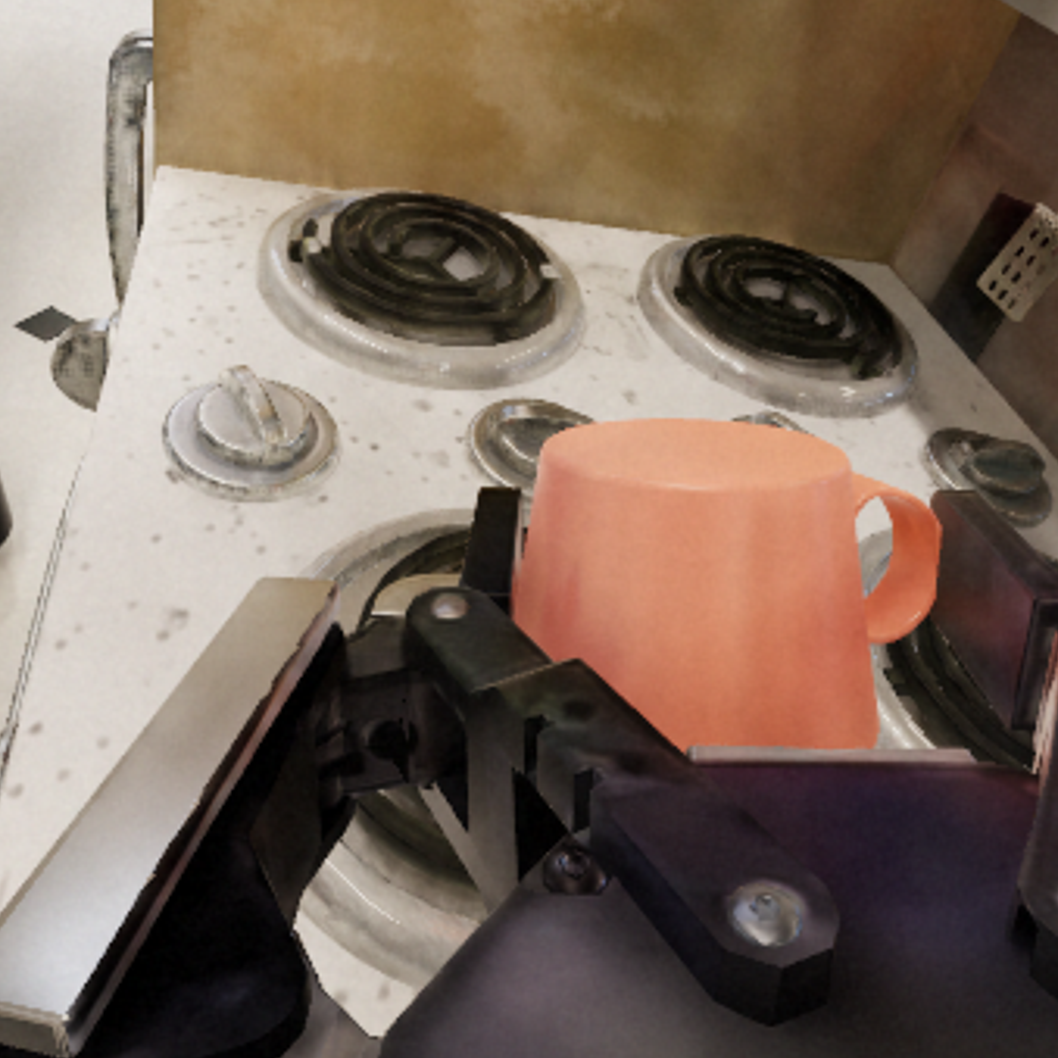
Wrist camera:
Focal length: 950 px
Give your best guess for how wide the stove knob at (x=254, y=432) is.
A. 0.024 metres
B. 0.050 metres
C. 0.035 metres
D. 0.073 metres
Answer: C
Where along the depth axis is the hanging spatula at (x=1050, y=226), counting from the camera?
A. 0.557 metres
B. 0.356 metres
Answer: B
